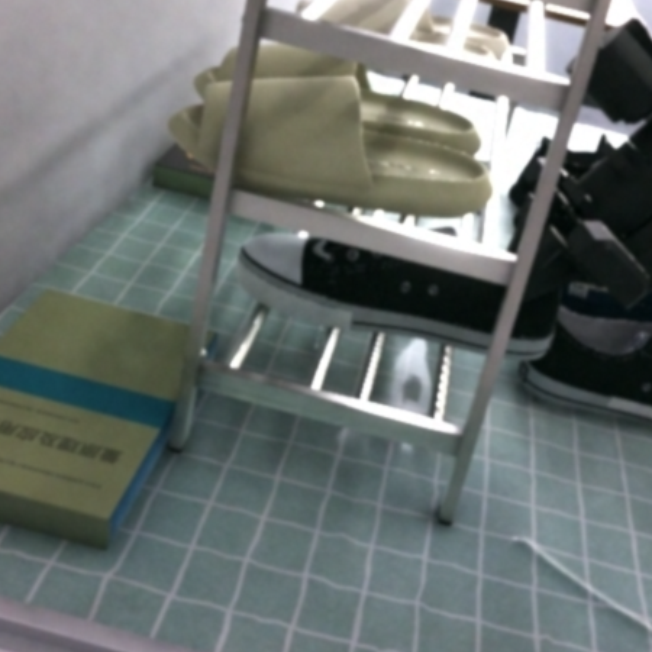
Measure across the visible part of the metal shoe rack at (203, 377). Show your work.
Physical size ~ 21.7 cm
Edge pixels: (223, 132), (546, 219)
Size in the image = sqrt((546 - 223)**2 + (219 - 132)**2) = 335 px
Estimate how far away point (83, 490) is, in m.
0.71
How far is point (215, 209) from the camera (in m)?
0.72
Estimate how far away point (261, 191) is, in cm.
73.1
